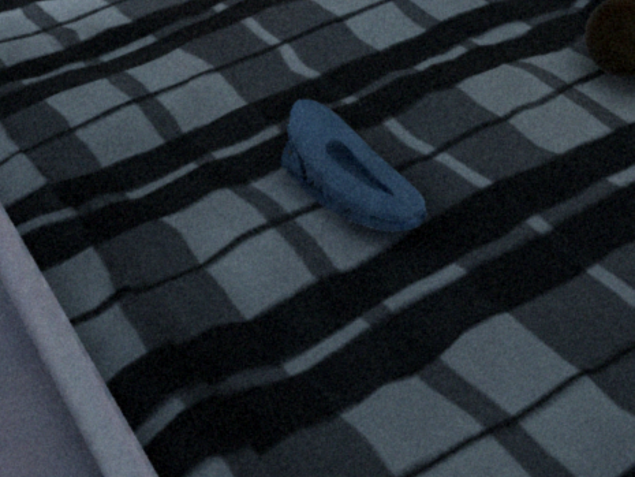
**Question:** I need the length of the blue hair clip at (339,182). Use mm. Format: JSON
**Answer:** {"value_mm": 34}

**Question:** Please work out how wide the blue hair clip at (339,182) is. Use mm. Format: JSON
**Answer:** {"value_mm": 16}

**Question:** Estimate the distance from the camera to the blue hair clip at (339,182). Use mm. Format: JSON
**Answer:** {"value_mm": 186}

